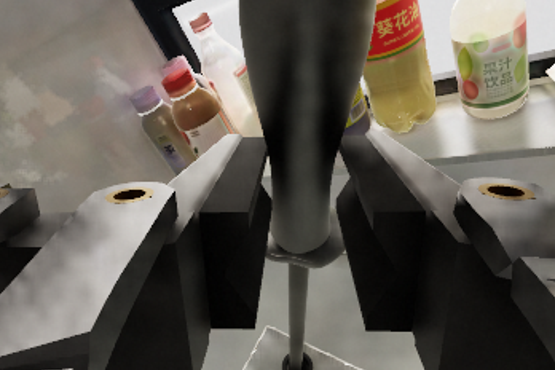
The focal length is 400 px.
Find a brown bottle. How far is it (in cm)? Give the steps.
Position in the image: (193, 110)
Endpoints: (180, 131), (221, 105)
Span in the image = sqrt((221 - 180)**2 + (131 - 105)**2) = 49 px
Real span ~ 6.6 cm
Depth = focal length * real span / span in the image = 400 * 6.6 / 49 = 53.9 cm
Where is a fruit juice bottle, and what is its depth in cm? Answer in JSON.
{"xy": [503, 19], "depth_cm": 37.6}
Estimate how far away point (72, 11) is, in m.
0.50
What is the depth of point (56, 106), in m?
0.48
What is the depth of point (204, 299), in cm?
6.3
